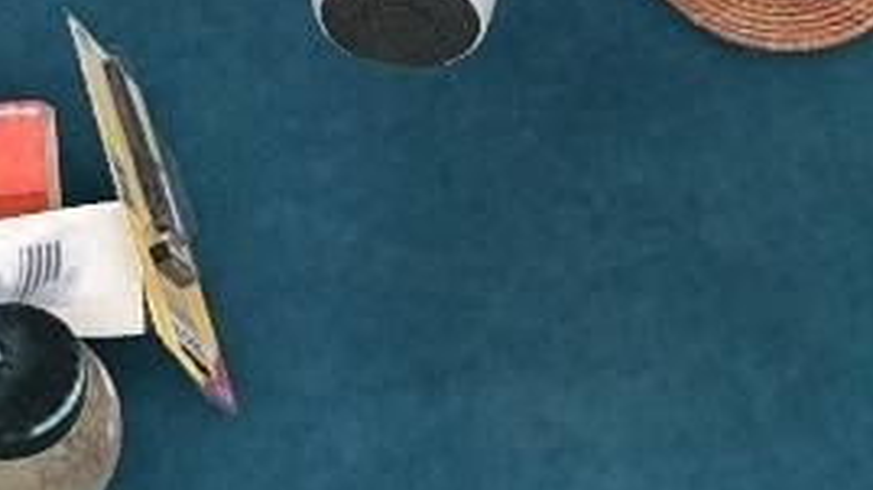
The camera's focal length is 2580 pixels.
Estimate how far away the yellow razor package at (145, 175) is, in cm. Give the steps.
Physical span ≈ 18.0 cm
Opposite edges: (109, 48), (210, 402)
Span in pixels = sqrt((210 - 109)^2 + (402 - 48)^2) = 368 px
Depth = focal length * physical span / span in pixels = 2580 * 18.0 / 368 = 126.2 cm
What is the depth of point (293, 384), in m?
1.221
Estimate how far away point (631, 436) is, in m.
1.230
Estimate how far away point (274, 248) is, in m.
1.259
